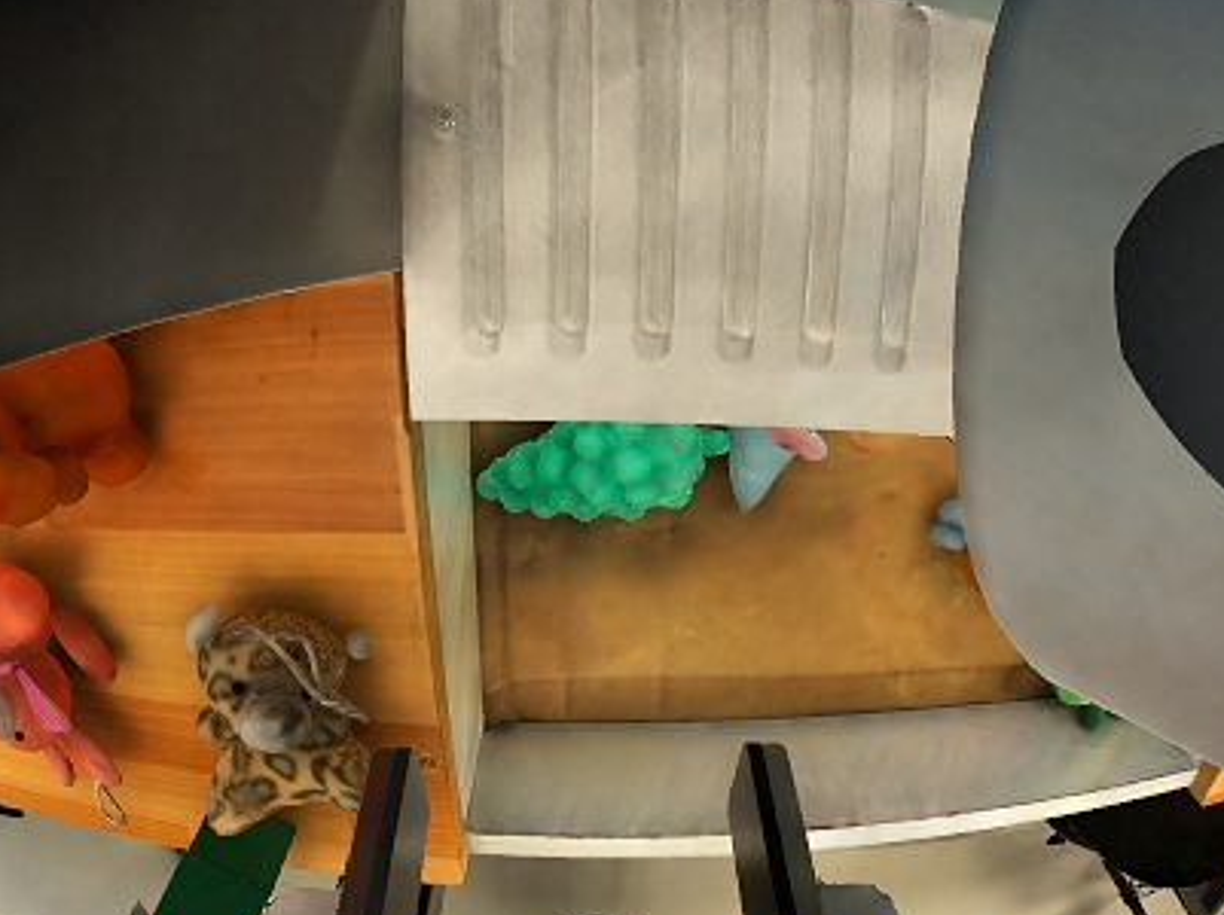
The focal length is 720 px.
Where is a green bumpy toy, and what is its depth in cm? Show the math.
Position in the image: (602, 477)
Edge pixels: (483, 471), (702, 471)
Apparent size = 702 - 483 = 219 px
True size ~ 7.3 cm
Distance = focal length * true size / apparent size = 720 * 7.3 / 219 = 24.0 cm
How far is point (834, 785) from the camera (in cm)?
25.0
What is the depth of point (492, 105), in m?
0.131
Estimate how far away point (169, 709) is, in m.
0.195
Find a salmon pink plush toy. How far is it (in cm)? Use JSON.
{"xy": [28, 709], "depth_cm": 16.1}
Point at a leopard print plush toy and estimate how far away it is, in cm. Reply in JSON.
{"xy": [288, 715], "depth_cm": 15.3}
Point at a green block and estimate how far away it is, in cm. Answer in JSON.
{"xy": [187, 901], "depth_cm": 16.7}
